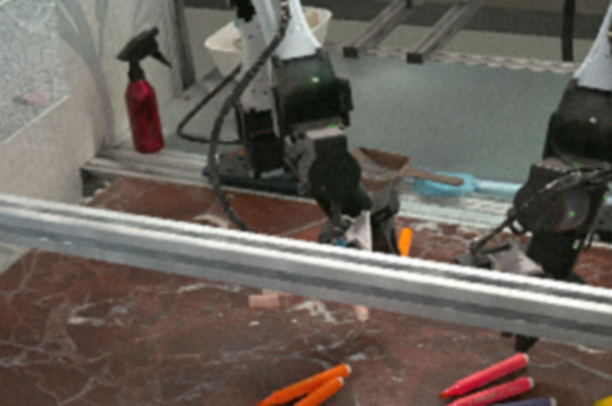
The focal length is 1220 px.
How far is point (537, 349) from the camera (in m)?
1.448
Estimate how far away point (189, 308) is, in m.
1.585
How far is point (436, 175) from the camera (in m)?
1.773
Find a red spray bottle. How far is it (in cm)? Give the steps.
Pixel: (150, 130)
Edges: (137, 82), (150, 153)
Size in the image = √((150 − 137)² + (153 − 82)²) = 72 px
Physical size ≈ 11.7 cm
Depth = focal length × physical size / size in the image = 1220 × 11.7 / 72 = 198.2 cm
